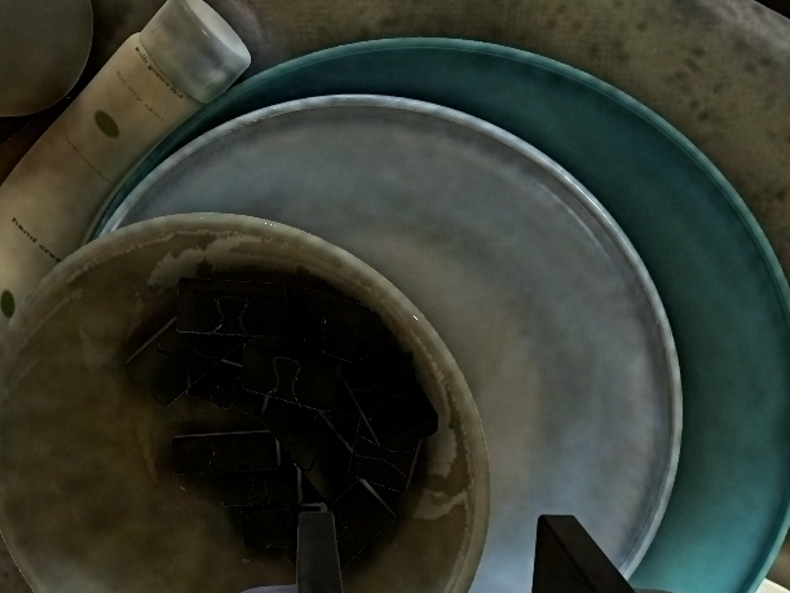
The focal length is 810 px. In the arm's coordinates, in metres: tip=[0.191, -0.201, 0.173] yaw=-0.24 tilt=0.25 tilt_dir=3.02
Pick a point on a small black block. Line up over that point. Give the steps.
Small black block: at (210, 313)
Where the gripper would land: (453, 427)
Gap right in the image ≈ -0.082 m
Gap up in the image ≈ 0.026 m
Image right, in the arm's axes = (cos(yaw), sin(yaw)) = (cos(-0.24), sin(-0.24)) = (0.971, -0.238)
Image up, in the arm's axes = (-sin(yaw), cos(yaw)) = (0.238, 0.971)
Move = gap right × image right + gap up × image up = -0.082 × (0.971, -0.238) + 0.026 × (0.238, 0.971) = (-0.073, 0.045) m
Target = tip + move = (0.191, -0.201) + (-0.073, 0.045) = (0.118, -0.156) m
Length of the move = √((-0.073)² + 0.045²) = 0.086 m
Lined up before moving (within 0.02 m)? 0.086 ≥ 0.02, so no
